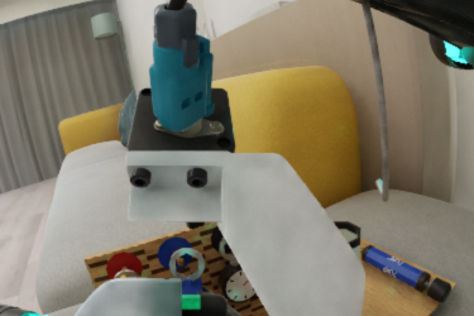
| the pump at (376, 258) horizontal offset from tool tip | right 239 millimetres |
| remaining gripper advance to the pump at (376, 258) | 150 millimetres |
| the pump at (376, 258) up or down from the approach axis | down |
